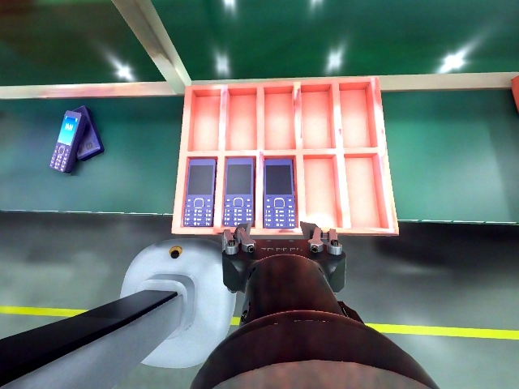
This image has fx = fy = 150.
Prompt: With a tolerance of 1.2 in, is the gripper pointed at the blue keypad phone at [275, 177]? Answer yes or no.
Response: No

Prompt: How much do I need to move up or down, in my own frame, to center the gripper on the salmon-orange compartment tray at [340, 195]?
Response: 1.3 in up

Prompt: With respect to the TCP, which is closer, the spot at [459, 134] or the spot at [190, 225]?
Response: The spot at [190, 225]

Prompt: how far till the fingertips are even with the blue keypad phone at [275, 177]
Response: Approx. 2.5 in

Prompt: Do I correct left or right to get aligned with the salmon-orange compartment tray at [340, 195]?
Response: Right

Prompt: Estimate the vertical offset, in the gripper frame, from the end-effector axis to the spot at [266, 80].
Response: 11.4 in up

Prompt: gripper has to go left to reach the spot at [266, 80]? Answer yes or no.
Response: Yes

